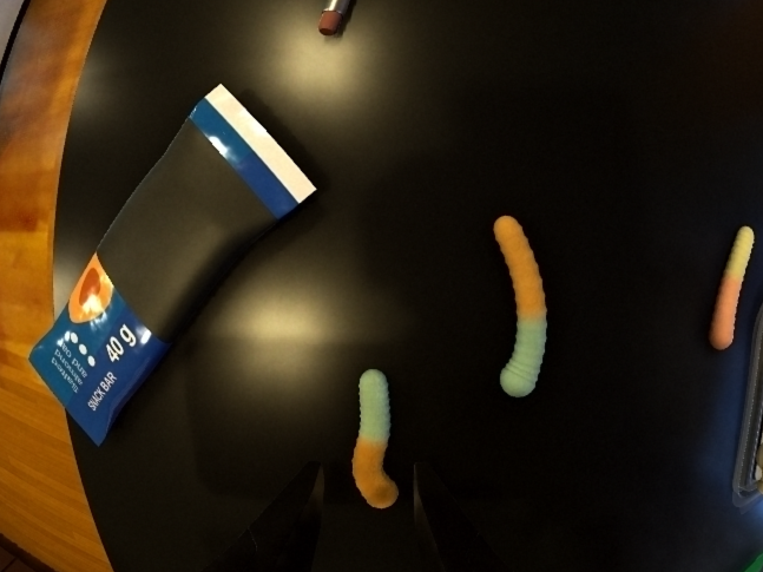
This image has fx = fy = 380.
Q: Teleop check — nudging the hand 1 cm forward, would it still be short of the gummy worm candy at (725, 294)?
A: Yes
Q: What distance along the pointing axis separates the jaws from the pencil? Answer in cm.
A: 3.8 cm
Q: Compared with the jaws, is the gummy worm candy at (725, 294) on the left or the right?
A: Right
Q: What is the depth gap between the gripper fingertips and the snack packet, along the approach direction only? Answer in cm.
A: 1.5 cm
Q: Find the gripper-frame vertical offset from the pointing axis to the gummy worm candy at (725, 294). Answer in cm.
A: Up 5.5 cm
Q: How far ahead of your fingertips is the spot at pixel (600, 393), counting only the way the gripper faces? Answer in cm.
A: 1.9 cm
